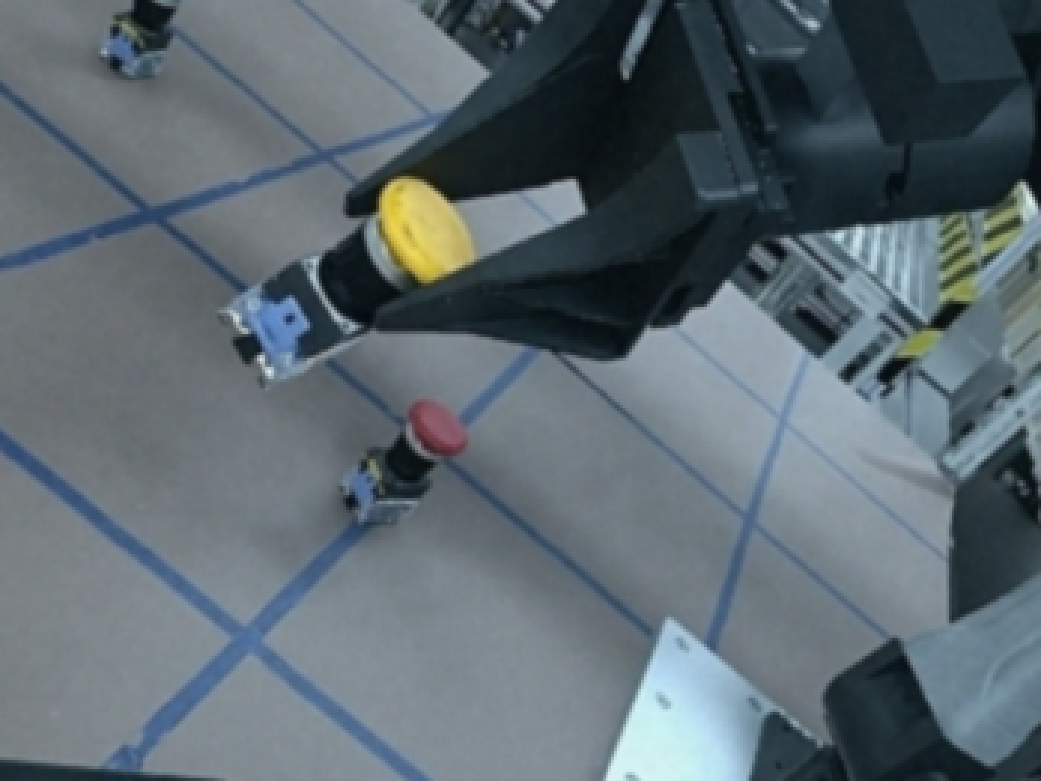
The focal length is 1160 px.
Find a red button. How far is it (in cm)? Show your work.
Location: (425, 442)
Opposite edges: (355, 515), (455, 414)
Span in pixels = √((455 − 355)² + (515 − 414)²) = 142 px
Actual span ≈ 8.5 cm
Depth = focal length × actual span / span in pixels = 1160 × 8.5 / 142 = 69.4 cm
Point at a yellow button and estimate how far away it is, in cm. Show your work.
Location: (335, 284)
Opposite edges: (238, 352), (453, 208)
Span in pixels = √((453 − 238)² + (352 − 208)²) = 259 px
Actual span ≈ 8.5 cm
Depth = focal length × actual span / span in pixels = 1160 × 8.5 / 259 = 38.1 cm
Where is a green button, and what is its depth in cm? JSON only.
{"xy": [150, 37], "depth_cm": 83.8}
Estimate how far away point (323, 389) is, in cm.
75.0
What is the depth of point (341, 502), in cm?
68.5
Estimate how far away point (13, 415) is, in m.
0.571
